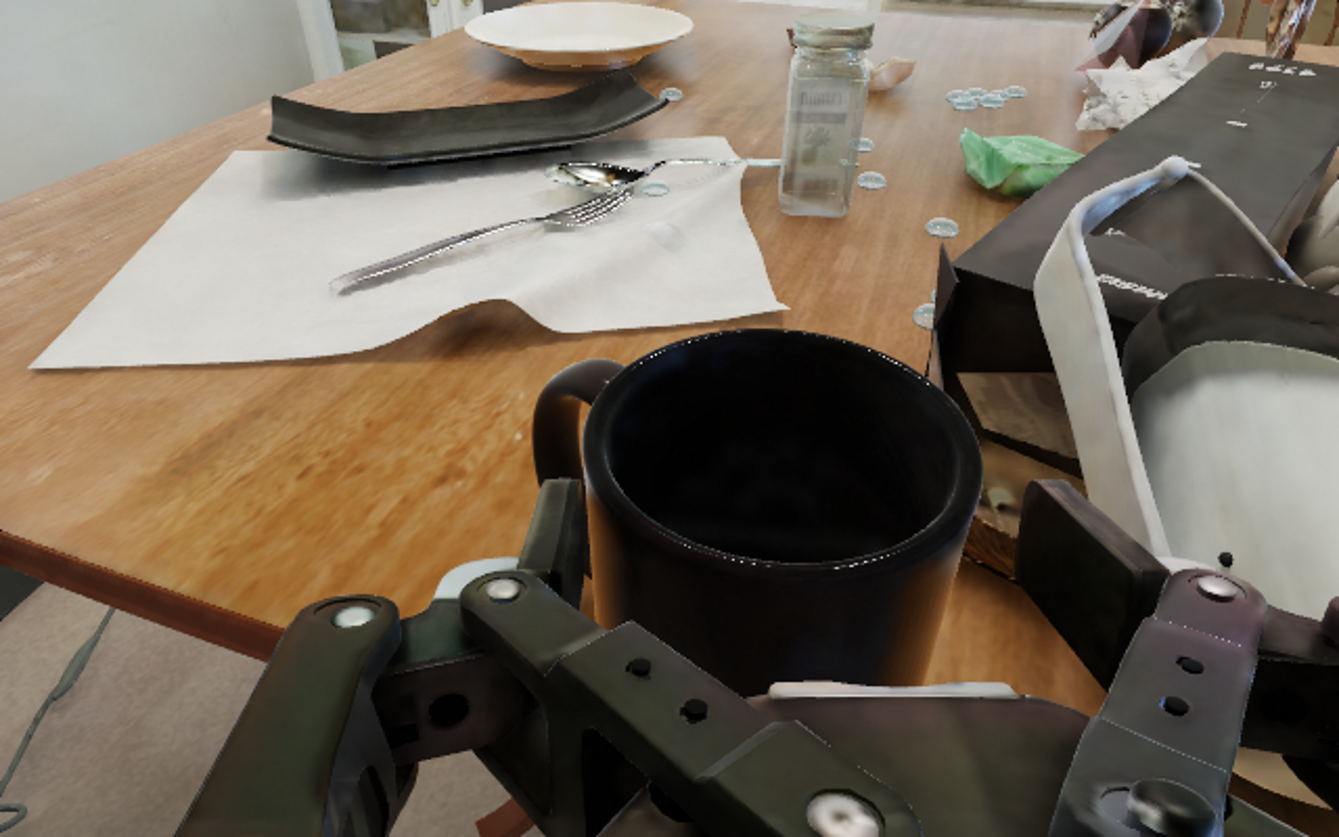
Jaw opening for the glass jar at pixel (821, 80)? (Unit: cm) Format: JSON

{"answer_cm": 4.3}

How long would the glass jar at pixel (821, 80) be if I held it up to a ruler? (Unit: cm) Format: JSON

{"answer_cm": 9.0}

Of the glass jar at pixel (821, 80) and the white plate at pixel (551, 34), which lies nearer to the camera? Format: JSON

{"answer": "glass jar"}

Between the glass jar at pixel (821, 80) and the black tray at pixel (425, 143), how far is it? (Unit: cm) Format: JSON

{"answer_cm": 27.9}

